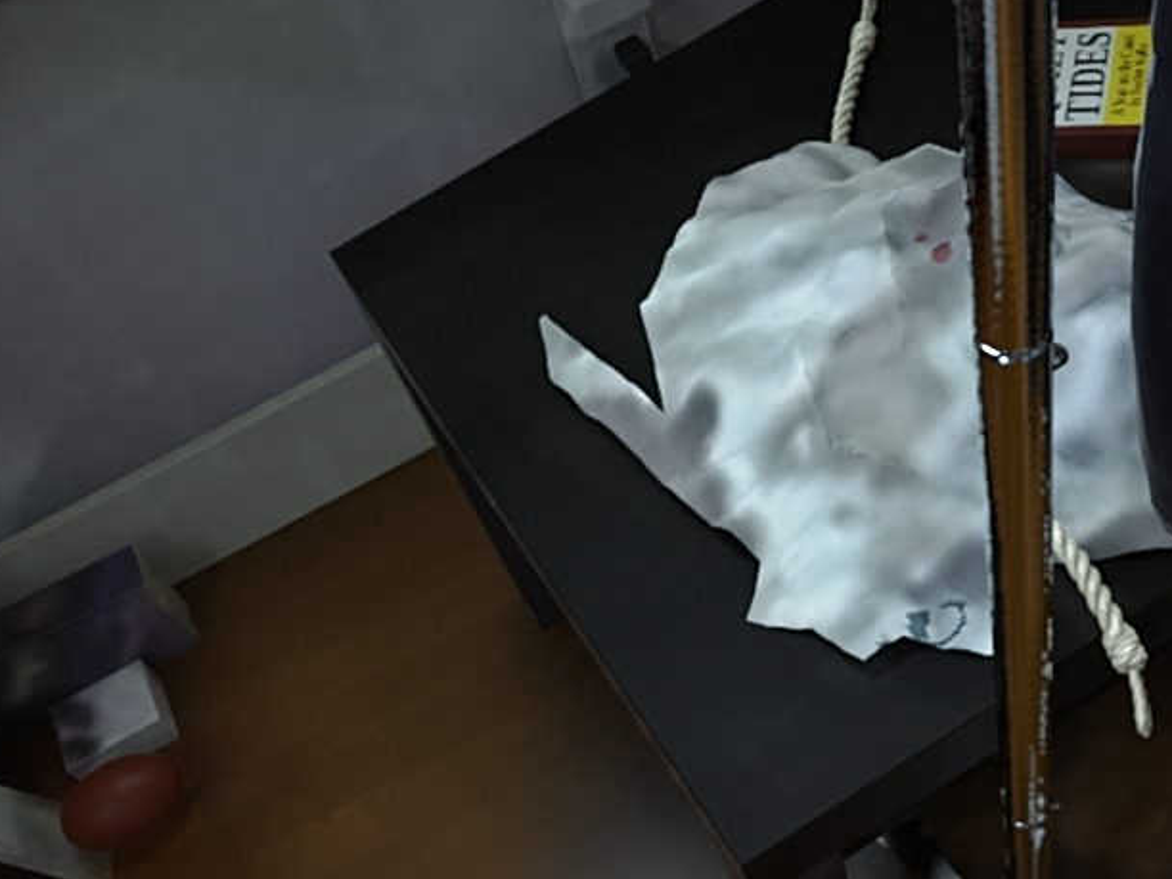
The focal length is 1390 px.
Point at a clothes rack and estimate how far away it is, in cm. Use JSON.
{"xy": [1004, 41], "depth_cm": 32.2}
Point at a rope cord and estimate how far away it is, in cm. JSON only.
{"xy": [1128, 659], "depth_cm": 64.8}
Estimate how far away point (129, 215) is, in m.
1.17
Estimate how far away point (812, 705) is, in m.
0.69
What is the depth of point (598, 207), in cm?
93.0
